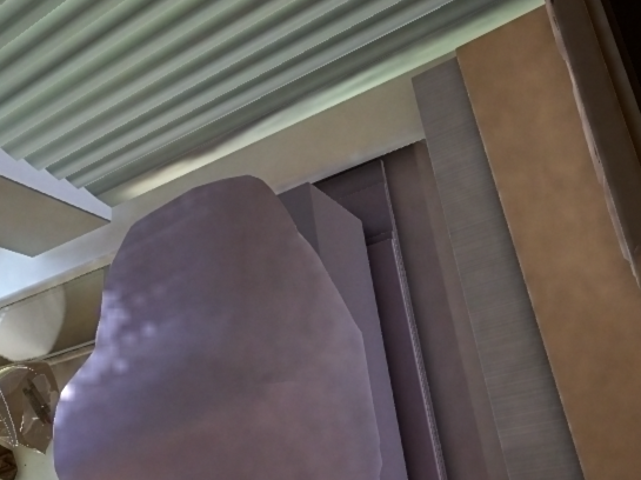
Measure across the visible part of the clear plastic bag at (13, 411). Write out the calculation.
Real size ≈ 12.9 cm
Edge pixels: (13, 363), (13, 448)
Size in pixels = 448 - 363 = 85 px
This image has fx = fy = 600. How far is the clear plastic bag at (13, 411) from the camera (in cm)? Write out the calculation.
Depth = focal length * real size / size in pixels = 600 * 12.9 / 85 = 91.1 cm
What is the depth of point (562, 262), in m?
0.266
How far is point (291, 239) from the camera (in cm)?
29.8
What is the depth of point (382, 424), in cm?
33.8
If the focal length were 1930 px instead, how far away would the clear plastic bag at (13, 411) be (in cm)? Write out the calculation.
Depth = focal length * real size / size in pixels = 1930 * 12.9 / 85 = 292.9 cm
